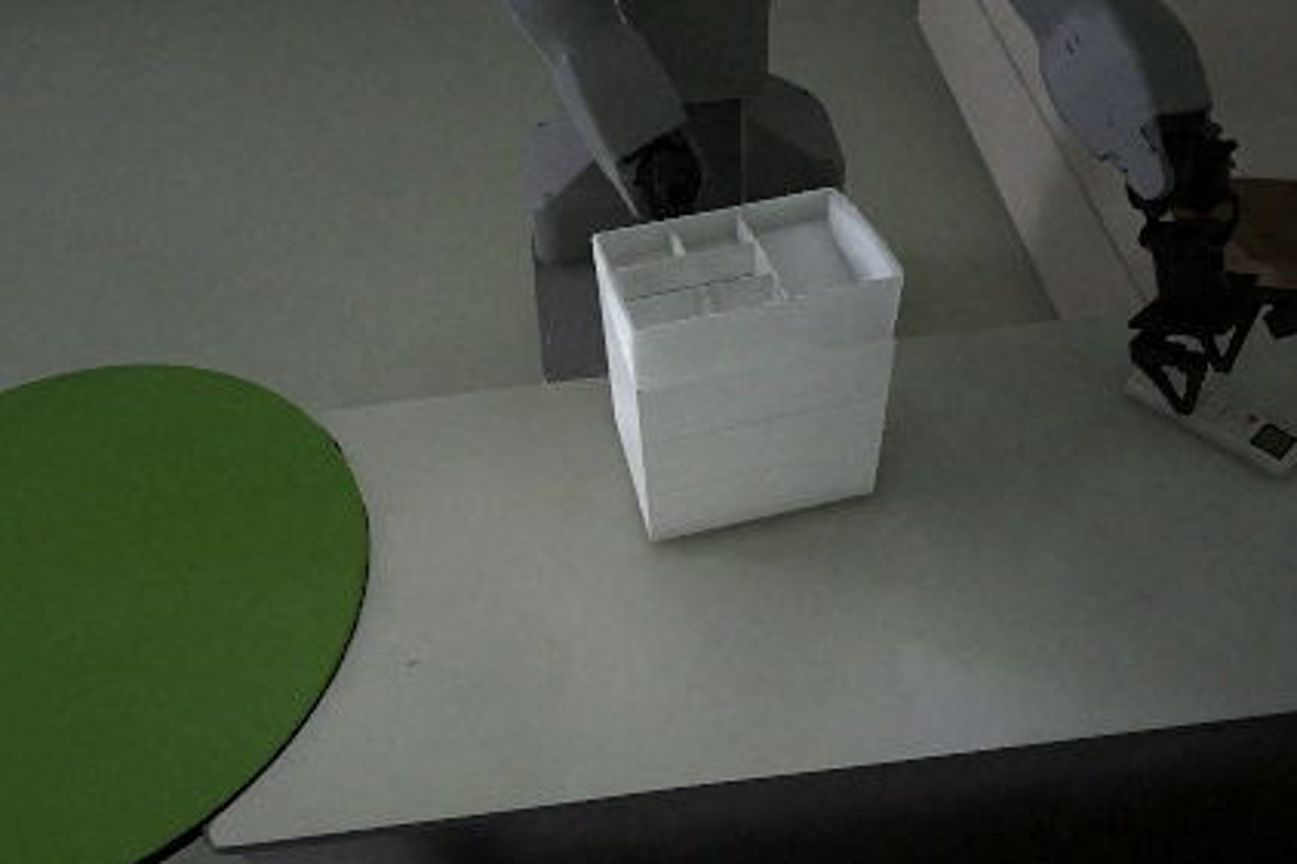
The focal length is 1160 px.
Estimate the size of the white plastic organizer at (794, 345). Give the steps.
True size ≈ 27.9 cm
Edge pixels: (731, 206), (792, 510)
Size in pixels = √((792 - 731)² + (510 - 206)²) = 310 px
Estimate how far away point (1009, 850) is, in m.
1.14
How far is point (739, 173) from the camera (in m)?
1.52
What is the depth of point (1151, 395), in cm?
112.1
